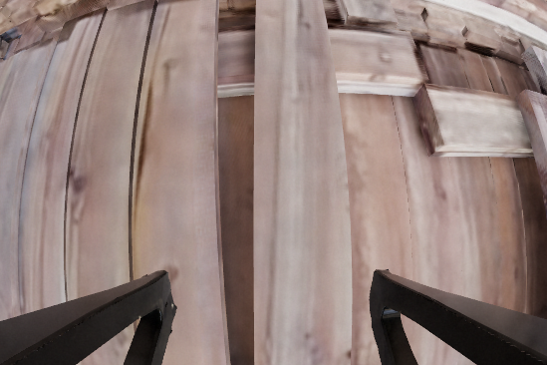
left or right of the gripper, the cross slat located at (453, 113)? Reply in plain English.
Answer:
Right, I think.
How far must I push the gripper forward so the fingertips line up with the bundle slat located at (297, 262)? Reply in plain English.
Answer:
About 61 millimeters, forward only.
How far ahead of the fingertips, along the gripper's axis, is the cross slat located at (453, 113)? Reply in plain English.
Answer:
About 143 millimeters, forward only.
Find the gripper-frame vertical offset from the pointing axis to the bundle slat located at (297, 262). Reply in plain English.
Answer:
Go 26 millimeters down.
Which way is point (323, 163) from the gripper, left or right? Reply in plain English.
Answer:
Right for point (323, 163).
